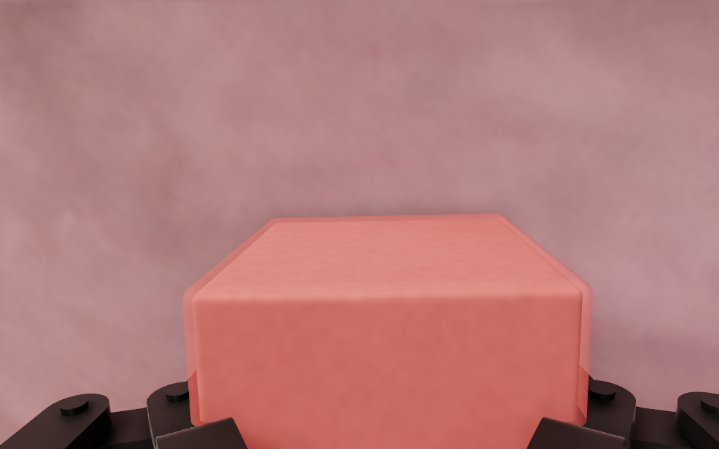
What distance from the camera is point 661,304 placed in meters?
0.18

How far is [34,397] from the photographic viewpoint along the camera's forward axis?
0.20 m

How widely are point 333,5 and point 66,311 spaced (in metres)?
0.14

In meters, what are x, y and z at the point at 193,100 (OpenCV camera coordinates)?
(-0.052, -0.039, 0.171)

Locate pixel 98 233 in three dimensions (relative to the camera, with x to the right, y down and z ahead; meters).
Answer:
(-0.088, 0.003, 0.183)

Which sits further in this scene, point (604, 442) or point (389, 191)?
point (389, 191)

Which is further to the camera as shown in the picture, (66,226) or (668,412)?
(66,226)

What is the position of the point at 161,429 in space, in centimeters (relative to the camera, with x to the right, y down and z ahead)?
(-3.5, 3.6, 9.6)

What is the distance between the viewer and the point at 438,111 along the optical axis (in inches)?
6.60

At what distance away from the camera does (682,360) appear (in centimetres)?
18.1

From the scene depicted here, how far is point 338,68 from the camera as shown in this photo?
16.7 centimetres

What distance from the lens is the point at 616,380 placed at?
0.18 meters

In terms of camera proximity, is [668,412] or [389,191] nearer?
[668,412]

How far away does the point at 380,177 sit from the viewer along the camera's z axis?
0.568ft

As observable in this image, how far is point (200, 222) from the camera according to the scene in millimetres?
180

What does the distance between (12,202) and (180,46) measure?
0.08 metres

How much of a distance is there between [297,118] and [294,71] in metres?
0.01

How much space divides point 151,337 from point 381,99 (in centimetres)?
11.4

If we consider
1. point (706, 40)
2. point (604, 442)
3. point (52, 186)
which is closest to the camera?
point (604, 442)

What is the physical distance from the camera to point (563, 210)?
172mm

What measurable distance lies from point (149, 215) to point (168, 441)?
11.1 cm

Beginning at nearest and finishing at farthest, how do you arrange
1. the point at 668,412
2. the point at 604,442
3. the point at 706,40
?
1. the point at 604,442
2. the point at 668,412
3. the point at 706,40

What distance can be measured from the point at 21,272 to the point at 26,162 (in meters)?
0.04
